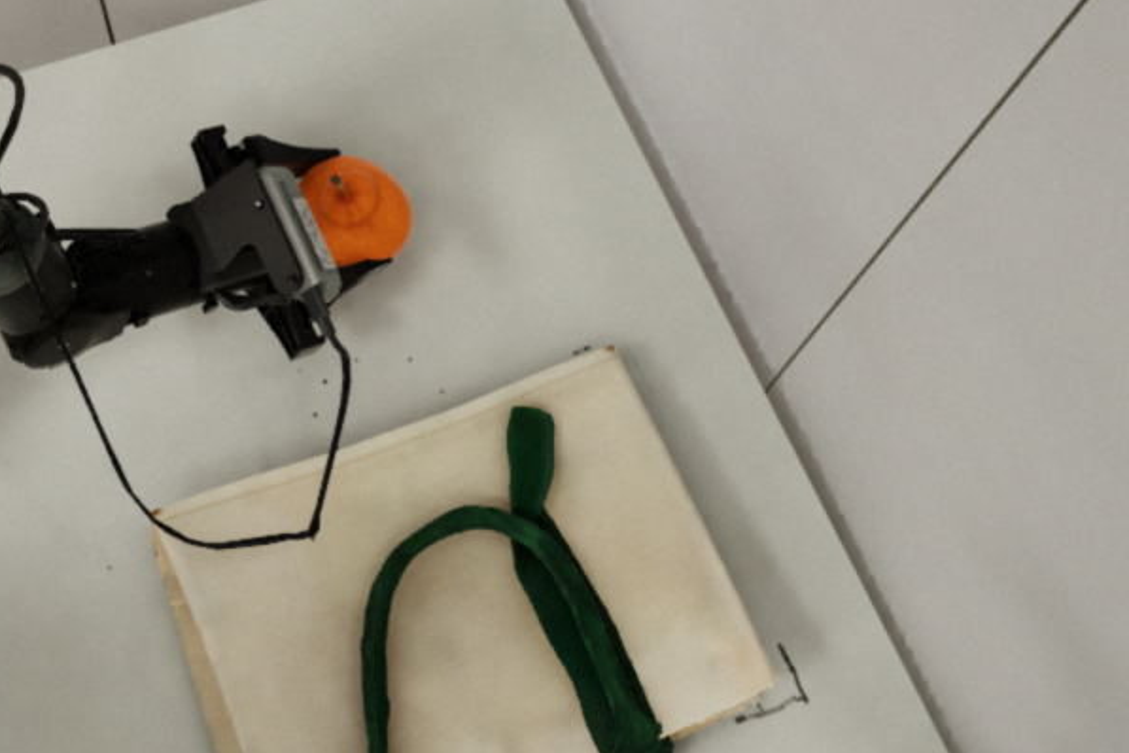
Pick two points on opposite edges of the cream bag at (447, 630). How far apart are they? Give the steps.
Real size ≈ 32.8 cm
Endpoints: (206, 723), (707, 531)
Size in the image = √((707 - 206)² + (723 - 531)²) = 537 px
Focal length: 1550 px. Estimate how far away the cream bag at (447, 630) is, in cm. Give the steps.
Depth = focal length · real size / size in the image = 1550 · 32.8 / 537 = 94.7 cm
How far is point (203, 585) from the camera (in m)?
0.929
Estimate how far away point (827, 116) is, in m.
0.919
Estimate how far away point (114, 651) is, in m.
0.965
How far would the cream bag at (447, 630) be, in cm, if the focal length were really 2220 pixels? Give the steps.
Depth = focal length · real size / size in the image = 2220 · 32.8 / 537 = 135.6 cm
